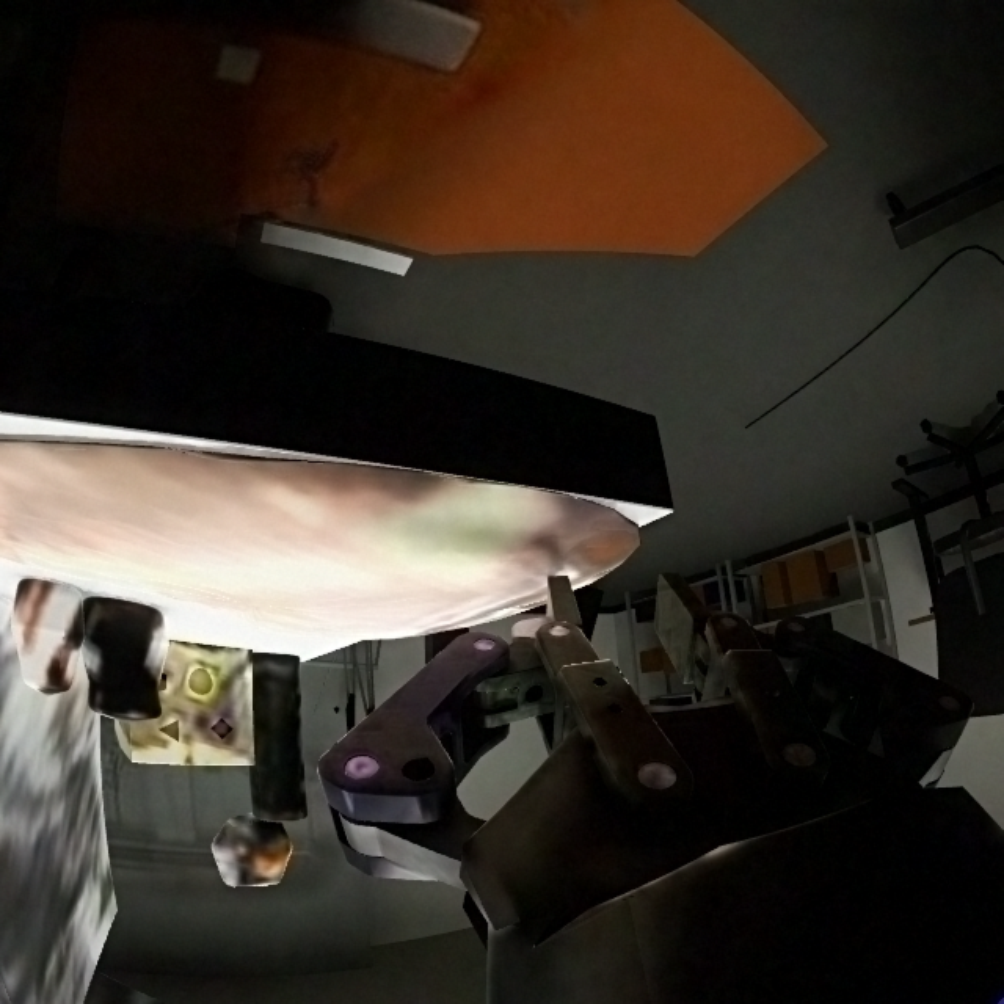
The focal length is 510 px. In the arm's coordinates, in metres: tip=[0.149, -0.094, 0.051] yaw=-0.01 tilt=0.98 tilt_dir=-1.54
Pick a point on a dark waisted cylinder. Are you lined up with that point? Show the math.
Dark waisted cylinder: pixel (121, 639)
Going straight down, the gripper lands at: (607, 564)
Error right in the image ≈ -0.247 m
Error up in the image ≈ -0.052 m
Image right, in the arm's axes = (cos(yaw), sin(yaw)) = (cos(-0.01), sin(-0.01)) = (1.000, -0.010)
Image up, in the arm's axes = (-sin(yaw), cos(yaw)) = (0.010, 1.000)
Move = error right * image right + error up * image up = -0.247 * (1.000, -0.010) + (-0.052) * (0.010, 1.000) = (-0.248, -0.050) m
Target = tip + move = (0.149, -0.094) + (-0.248, -0.050) = (-0.099, -0.144) m
Distance to move = sqrt((-0.248)^2 + (-0.050)^2) = 0.253 m
Lined up (within 0.02 m)? 0.253 >= 0.02, so no
